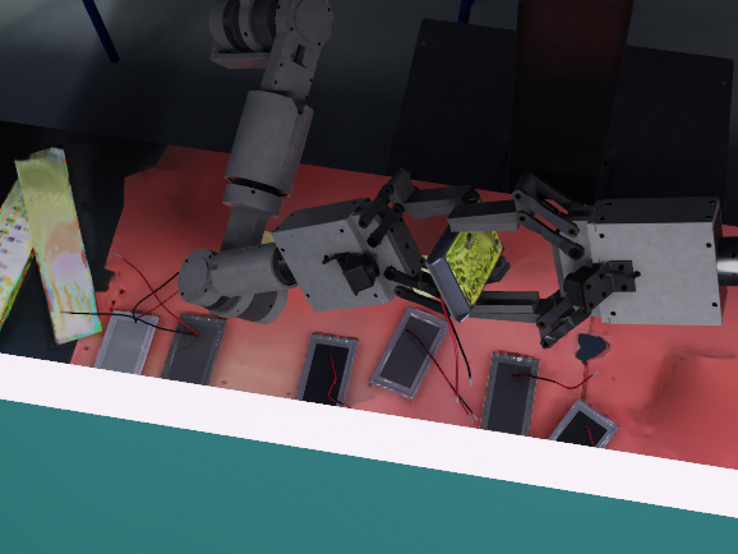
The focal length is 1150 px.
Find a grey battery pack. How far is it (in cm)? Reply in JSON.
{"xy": [397, 366], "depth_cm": 138.7}
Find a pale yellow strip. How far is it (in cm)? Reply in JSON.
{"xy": [75, 289], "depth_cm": 144.1}
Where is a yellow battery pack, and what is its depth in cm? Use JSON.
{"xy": [459, 275], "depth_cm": 90.8}
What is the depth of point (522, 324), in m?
1.43
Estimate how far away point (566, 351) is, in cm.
141.5
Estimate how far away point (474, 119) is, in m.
1.99
